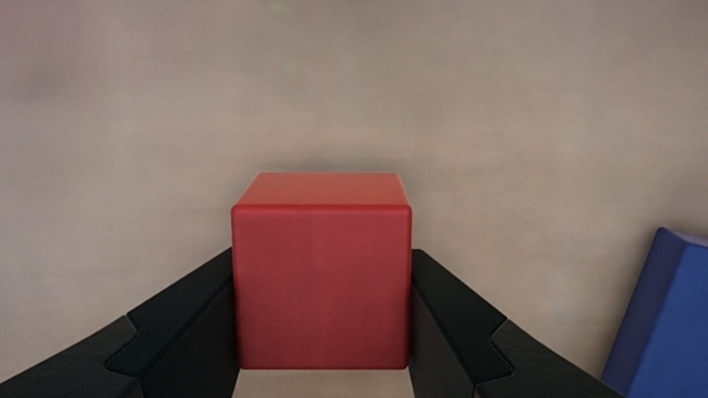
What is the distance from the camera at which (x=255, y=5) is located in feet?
0.47

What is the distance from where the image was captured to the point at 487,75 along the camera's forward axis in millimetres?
145

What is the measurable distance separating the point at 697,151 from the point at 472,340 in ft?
0.33

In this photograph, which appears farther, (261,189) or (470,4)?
(470,4)

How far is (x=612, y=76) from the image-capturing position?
0.14 meters

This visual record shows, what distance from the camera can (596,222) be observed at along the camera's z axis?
0.15 metres

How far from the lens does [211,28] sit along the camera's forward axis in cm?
14.3

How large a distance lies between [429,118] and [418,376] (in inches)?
2.59

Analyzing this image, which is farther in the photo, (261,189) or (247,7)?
(247,7)

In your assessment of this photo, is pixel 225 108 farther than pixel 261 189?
Yes

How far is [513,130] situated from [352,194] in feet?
0.19

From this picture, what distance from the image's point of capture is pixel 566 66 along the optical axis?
0.14 metres

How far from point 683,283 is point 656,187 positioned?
0.02m

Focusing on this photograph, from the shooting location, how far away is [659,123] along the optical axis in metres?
0.15

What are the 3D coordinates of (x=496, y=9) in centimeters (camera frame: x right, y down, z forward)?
(3.3, -4.3, 14.1)

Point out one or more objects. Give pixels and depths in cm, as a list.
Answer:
- red cube (303,238): 10.1 cm

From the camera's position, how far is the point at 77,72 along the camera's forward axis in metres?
0.15

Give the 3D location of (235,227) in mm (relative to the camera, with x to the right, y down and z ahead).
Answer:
(-20, 5, 101)
